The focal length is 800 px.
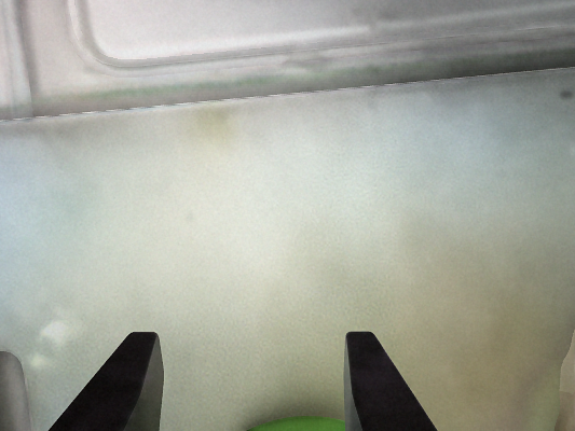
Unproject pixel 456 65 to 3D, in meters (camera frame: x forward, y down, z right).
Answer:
(0.260, -0.049, 0.055)

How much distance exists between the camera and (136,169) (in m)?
0.235

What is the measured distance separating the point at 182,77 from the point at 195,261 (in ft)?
0.199

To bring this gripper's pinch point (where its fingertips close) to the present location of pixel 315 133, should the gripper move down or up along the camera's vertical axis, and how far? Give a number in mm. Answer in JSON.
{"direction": "up", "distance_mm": 46}

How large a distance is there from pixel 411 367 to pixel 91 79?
135 millimetres

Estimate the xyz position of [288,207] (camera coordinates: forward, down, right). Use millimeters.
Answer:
(238, -2, 0)

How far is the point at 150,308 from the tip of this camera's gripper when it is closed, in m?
0.119

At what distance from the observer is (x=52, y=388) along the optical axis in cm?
23.5

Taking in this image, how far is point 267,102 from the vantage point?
0.777ft

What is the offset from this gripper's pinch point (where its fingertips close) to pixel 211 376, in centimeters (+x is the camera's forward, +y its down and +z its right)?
(11.6, 2.7, -1.7)

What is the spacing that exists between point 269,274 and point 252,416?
4.3 cm

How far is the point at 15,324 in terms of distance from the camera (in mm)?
234

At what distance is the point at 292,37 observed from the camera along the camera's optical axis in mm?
250

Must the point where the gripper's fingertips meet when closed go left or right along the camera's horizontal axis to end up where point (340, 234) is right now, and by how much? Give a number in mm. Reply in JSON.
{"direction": "right", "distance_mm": 21}

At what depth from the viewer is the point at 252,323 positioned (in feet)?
0.783

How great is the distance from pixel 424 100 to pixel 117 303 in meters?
0.110

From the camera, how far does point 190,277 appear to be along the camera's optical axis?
0.237 meters

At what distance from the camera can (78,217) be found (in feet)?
0.768

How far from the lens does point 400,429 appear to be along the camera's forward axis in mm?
98

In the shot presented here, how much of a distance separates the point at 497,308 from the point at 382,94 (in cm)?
7.5

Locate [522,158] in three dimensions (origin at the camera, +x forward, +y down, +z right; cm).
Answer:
(24.3, -1.7, 7.2)

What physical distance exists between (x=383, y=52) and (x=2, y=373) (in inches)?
6.18
